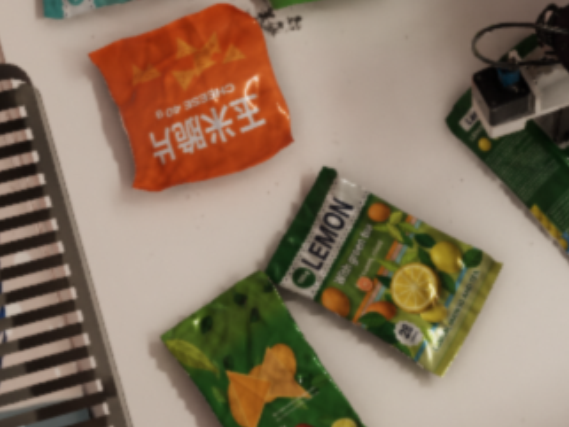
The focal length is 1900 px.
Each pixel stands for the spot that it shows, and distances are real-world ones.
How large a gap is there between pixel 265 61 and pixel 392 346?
23.9 centimetres

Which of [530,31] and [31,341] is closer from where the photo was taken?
[31,341]

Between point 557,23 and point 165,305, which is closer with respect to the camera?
point 557,23

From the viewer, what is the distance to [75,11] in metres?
1.50

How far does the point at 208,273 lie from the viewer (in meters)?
1.47

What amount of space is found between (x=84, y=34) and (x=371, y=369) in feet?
1.15

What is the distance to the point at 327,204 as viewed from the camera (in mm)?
1431

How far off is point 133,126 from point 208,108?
0.207ft

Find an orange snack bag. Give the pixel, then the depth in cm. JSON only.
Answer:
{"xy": [179, 98], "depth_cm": 144.4}

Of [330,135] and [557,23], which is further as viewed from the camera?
[330,135]

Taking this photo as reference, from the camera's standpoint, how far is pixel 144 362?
1475 millimetres

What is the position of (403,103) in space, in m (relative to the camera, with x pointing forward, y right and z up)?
(1.446, 0.091, 0.084)

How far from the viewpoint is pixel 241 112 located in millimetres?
1442

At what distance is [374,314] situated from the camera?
4.643 ft

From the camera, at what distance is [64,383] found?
3.736 feet

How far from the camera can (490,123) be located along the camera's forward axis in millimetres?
1280

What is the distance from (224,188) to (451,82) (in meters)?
0.19

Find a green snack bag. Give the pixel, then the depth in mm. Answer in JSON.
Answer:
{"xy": [369, 236], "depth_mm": 1419}

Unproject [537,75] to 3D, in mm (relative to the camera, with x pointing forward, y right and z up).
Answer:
(1270, 171, 93)
